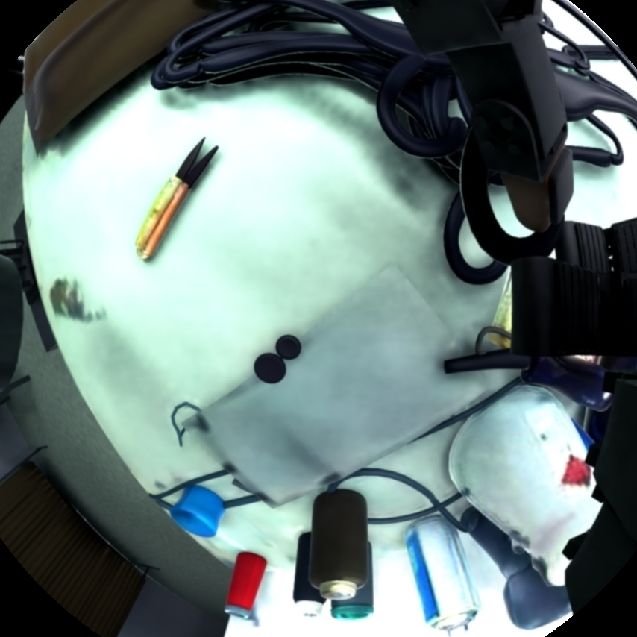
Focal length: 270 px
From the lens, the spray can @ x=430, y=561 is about 17.2 centimetres away.
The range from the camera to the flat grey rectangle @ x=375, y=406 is 18.3 centimetres.
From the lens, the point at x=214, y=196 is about 16.5 centimetres away.
